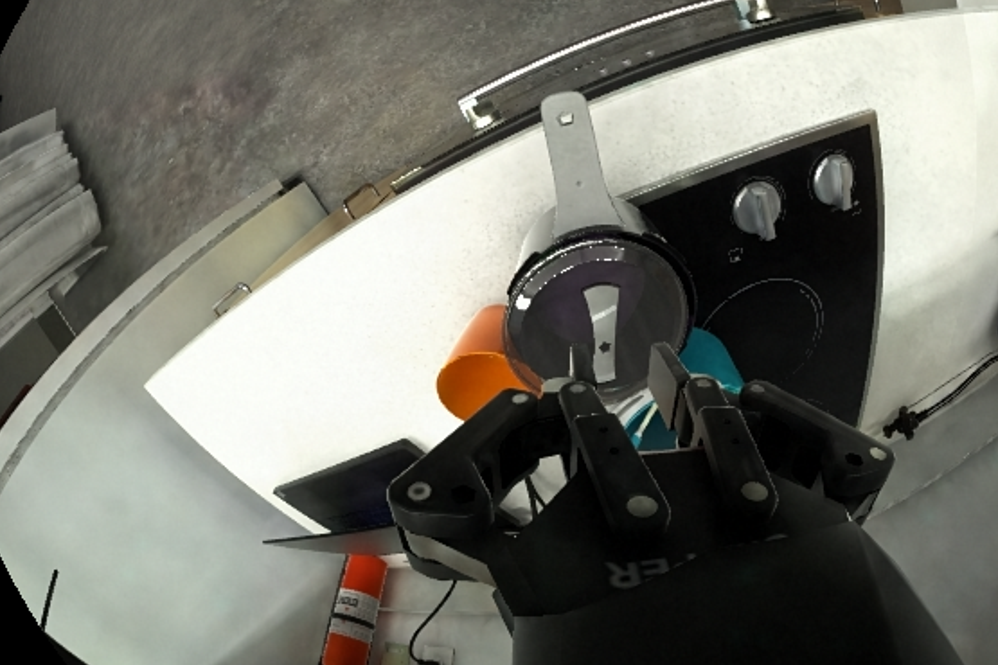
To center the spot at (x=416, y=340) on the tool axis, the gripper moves 14.7 cm to the left and 6.2 cm down.
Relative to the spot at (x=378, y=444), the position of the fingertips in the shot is higher.
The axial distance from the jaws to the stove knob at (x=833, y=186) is 10.9 cm.
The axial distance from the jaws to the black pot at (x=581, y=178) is 4.8 cm.
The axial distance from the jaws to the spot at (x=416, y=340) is 17.1 cm.
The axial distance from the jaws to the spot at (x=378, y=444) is 21.7 cm.
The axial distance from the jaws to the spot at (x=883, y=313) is 15.7 cm.
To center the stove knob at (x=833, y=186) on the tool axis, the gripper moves 19.4 cm to the right and 9.0 cm up.
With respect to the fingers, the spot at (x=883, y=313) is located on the right.
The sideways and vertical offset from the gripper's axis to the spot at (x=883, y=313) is 33.8 cm to the right and 3.0 cm down.
